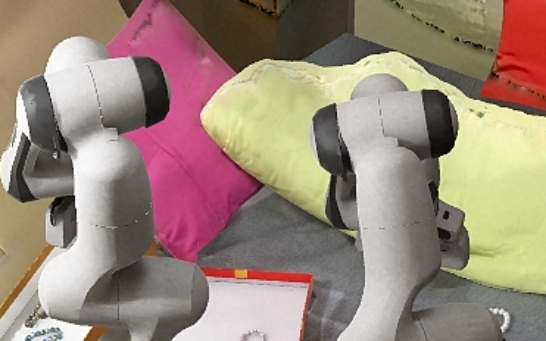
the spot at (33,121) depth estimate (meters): 2.73
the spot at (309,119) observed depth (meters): 3.63
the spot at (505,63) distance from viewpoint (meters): 3.92
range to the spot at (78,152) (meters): 2.75
